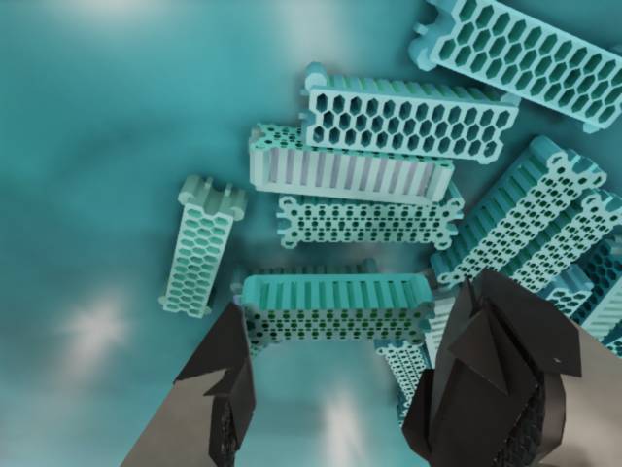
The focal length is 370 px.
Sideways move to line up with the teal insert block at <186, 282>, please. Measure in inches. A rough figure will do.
2 inches left
